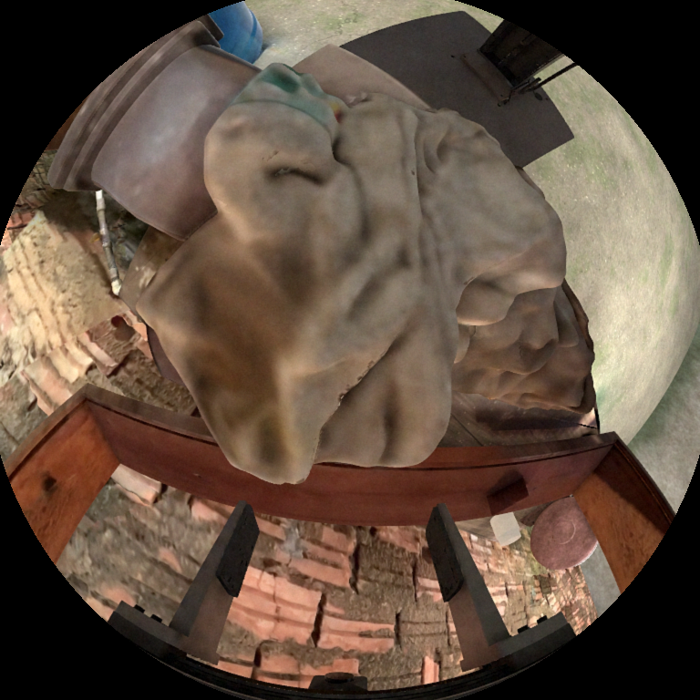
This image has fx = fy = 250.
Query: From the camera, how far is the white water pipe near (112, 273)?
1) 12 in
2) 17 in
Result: 2
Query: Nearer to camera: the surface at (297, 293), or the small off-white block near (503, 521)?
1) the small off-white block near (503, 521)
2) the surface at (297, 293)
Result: 2
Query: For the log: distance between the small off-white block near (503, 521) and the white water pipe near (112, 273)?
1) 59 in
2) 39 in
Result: 2
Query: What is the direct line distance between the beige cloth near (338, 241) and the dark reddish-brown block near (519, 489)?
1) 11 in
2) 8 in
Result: 1
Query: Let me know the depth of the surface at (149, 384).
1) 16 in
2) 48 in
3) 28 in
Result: 1
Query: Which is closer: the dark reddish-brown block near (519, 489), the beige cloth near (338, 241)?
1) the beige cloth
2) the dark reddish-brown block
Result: 1
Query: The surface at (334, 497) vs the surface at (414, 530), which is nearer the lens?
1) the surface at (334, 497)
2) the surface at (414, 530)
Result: 1
